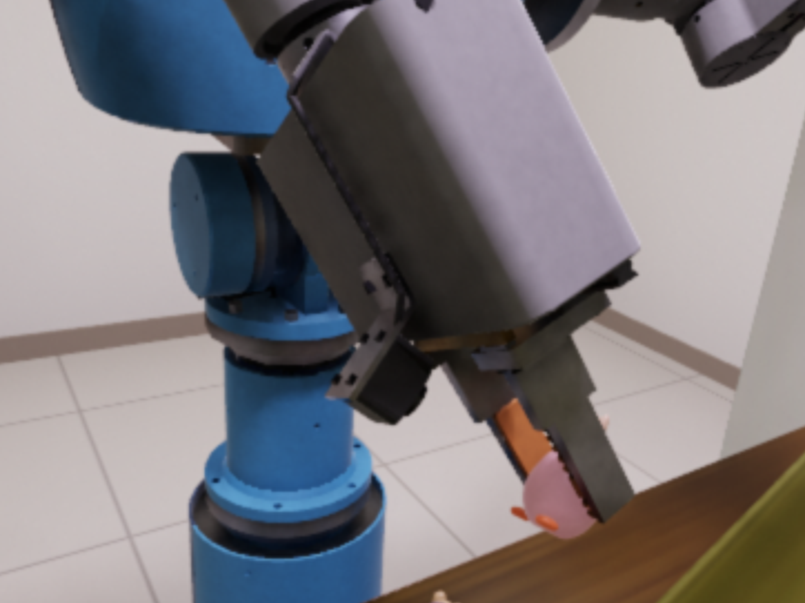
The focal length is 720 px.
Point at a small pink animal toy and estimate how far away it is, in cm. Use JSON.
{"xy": [559, 517], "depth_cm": 24.2}
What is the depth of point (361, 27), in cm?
16.6
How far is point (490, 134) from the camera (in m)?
0.173
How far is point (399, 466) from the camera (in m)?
1.854
